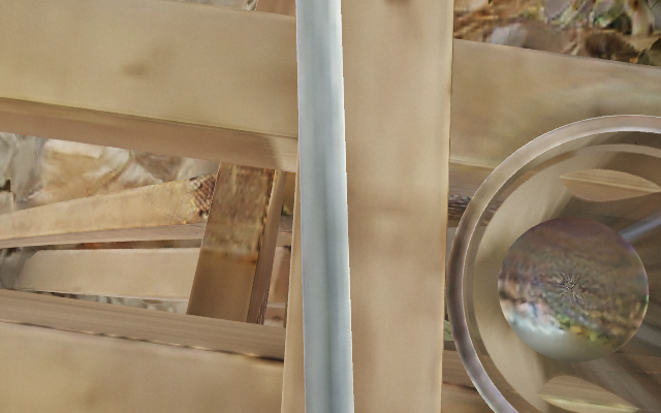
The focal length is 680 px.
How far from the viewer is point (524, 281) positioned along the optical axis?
24.7cm

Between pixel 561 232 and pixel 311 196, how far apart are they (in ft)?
0.566

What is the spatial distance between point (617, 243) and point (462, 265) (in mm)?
97

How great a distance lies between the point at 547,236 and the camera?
24.7cm

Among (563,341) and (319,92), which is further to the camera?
(563,341)

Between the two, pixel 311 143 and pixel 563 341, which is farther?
pixel 563 341

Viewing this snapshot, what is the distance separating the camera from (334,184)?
98 millimetres

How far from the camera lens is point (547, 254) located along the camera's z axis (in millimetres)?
247

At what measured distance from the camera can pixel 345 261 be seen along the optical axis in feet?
0.321

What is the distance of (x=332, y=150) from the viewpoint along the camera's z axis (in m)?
0.099

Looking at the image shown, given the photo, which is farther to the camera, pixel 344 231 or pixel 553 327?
pixel 553 327

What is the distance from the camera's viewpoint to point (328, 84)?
100mm

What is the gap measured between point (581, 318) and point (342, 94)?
0.176 m

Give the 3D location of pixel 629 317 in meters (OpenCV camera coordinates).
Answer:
(0.106, 0.039, 0.240)

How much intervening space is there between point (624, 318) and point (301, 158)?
0.183 metres

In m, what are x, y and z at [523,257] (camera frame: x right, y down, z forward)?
(0.071, 0.019, 0.248)

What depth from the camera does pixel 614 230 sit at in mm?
244
